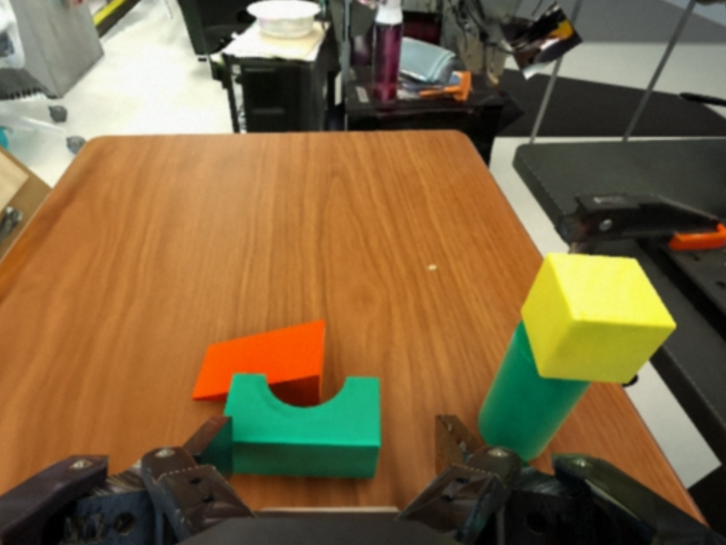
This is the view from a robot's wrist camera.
Between the surface at (x=651, y=347) and the folded cloths at (x=430, y=67), the lens is nearest to the surface at (x=651, y=347).
Comparing the yellow box at (x=612, y=301) with the green cylinder at (x=545, y=405), the nearer to the camera is the yellow box.
The estimated depth of the purple bottle at (x=382, y=40) from the camera is 111 cm.
Looking at the surface at (x=74, y=531) and the surface at (x=327, y=276), the one further back is the surface at (x=327, y=276).
A straight line from the purple bottle at (x=382, y=40) to the yellow box at (x=612, y=301) would be 114 cm long.
